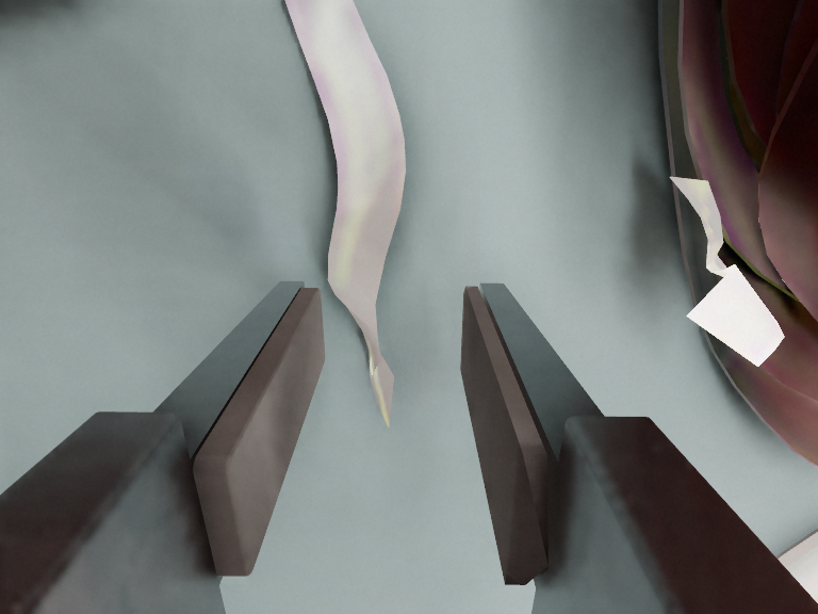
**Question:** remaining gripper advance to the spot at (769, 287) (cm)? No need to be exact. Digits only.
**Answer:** 3

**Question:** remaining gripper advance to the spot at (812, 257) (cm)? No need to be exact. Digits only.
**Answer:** 2

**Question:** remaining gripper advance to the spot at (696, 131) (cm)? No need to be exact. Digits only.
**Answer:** 3

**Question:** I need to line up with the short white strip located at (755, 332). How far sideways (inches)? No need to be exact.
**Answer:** 3 to the right

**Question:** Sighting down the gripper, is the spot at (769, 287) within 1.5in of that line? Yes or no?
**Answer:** No

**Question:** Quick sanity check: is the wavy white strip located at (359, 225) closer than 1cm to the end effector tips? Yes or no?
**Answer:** No

